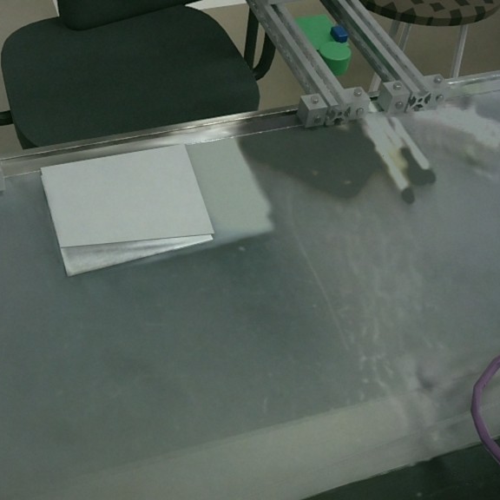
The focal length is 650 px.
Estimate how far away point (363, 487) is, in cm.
49.8
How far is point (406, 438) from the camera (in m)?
0.528
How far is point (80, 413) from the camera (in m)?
0.535
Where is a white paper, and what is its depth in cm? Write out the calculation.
Location: (85, 202)
Edge pixels: (53, 223), (198, 186)
Size in the image = sqrt((198 - 53)^2 + (223 - 186)^2) = 150 px
Real size: about 16.2 cm
Distance from the camera = focal length * real size / size in the image = 650 * 16.2 / 150 = 70.2 cm
